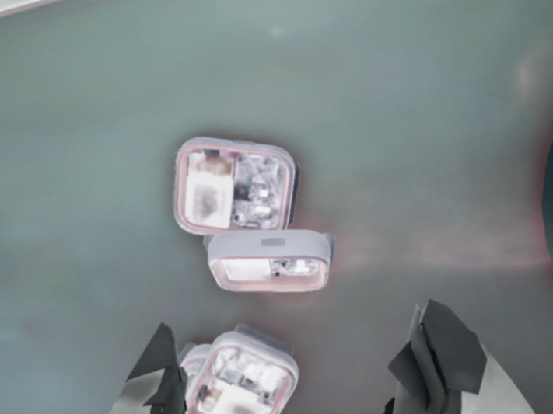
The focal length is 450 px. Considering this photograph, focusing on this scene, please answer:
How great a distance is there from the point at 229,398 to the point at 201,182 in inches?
3.61

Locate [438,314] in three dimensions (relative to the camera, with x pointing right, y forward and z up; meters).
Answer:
(0.039, 0.107, -0.026)

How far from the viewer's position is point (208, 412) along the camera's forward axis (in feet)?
0.627

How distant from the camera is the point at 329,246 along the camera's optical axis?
0.538 ft

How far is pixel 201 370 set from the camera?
182 millimetres

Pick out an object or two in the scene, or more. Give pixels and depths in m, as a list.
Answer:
- pink case (294, 266): 0.178 m

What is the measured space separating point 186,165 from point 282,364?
0.287 feet

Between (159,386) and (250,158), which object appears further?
(250,158)

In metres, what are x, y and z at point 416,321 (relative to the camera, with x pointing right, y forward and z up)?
(0.034, 0.109, -0.028)

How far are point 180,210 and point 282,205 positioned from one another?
0.132ft

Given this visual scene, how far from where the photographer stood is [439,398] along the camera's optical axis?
0.093 m

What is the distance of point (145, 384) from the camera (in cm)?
11.0

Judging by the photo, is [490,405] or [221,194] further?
[221,194]

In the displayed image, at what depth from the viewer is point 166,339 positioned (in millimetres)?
122

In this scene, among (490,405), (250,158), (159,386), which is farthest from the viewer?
(250,158)

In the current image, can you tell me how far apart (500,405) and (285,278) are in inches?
4.28

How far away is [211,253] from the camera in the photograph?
0.161m

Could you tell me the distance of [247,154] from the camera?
17.2 centimetres
